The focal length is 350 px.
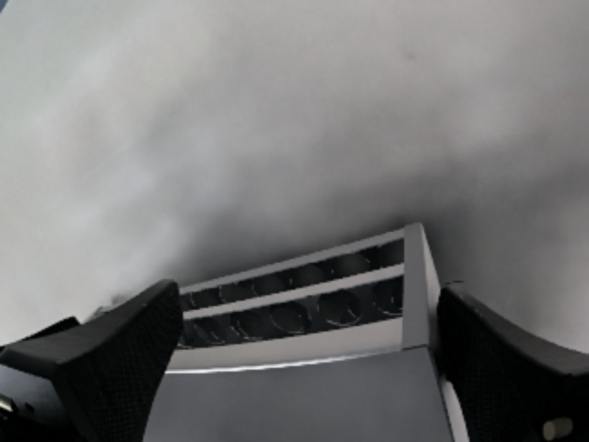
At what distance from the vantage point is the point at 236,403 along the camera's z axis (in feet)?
0.43

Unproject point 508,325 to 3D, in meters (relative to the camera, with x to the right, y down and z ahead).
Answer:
(0.064, 0.031, 0.088)

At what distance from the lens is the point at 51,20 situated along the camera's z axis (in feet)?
0.64

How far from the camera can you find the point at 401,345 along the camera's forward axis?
9.3cm

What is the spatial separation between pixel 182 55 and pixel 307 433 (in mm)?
202

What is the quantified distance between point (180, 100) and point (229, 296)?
0.421 ft

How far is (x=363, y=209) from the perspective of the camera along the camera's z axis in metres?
0.18

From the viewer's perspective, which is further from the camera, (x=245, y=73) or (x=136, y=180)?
(x=136, y=180)

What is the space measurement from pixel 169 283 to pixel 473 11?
6.85 inches

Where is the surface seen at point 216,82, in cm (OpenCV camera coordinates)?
(-4.2, -7.6, 17.8)

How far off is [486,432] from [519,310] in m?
0.12

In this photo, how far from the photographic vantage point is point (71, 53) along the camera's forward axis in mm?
200

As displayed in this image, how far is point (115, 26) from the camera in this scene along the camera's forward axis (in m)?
0.18

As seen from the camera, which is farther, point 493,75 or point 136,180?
point 136,180

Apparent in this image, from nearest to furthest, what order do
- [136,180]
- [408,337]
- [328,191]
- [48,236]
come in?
[408,337] → [328,191] → [136,180] → [48,236]

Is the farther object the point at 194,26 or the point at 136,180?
the point at 136,180

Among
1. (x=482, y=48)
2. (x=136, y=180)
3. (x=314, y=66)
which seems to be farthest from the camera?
(x=136, y=180)

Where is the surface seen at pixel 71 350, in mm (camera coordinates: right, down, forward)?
(-50, 29, 64)

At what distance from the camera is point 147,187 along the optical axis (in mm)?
217

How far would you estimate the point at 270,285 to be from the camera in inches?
8.42

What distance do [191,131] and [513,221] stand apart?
18.3 centimetres

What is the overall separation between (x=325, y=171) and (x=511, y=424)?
0.14 m

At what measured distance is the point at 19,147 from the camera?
252mm
